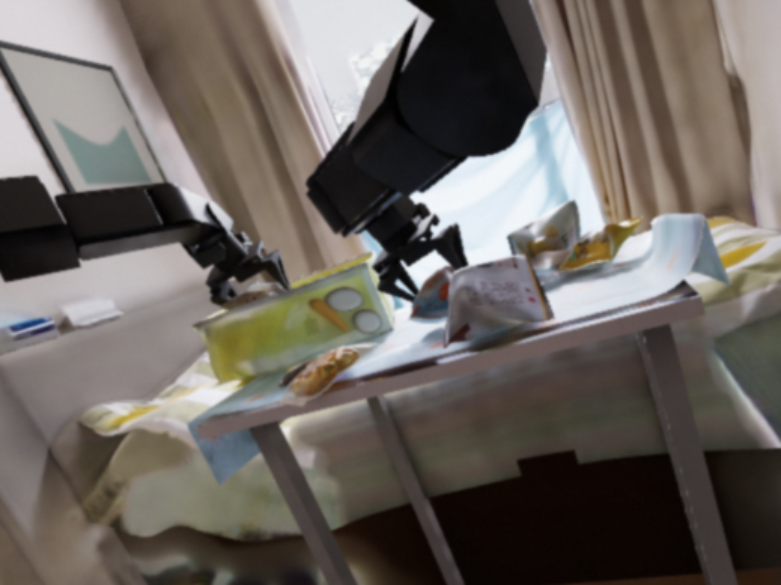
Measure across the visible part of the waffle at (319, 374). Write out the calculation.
Real size ≈ 11.4 cm
Edges: (286, 404), (356, 343)
Size in pixels = sqrt((356 - 286)^2 + (404 - 343)^2) = 93 px
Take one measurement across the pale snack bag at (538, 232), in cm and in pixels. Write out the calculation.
Real size ≈ 12.4 cm
Edges: (508, 241), (580, 222)
Size in pixels = sqrt((580 - 508)^2 + (241 - 222)^2) = 74 px
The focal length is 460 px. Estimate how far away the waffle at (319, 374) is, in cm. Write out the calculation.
Distance from the camera = focal length * real size / size in pixels = 460 * 11.4 / 93 = 56.4 cm
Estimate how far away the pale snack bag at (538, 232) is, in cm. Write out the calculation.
Distance from the camera = focal length * real size / size in pixels = 460 * 12.4 / 74 = 77.1 cm
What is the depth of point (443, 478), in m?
1.036
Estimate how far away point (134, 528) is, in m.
1.295
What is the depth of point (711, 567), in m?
0.569
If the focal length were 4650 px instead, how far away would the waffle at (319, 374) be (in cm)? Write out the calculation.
Distance from the camera = focal length * real size / size in pixels = 4650 * 11.4 / 93 = 570.0 cm
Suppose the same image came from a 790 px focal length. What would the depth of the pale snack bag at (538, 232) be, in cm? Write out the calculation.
Distance from the camera = focal length * real size / size in pixels = 790 * 12.4 / 74 = 132.4 cm
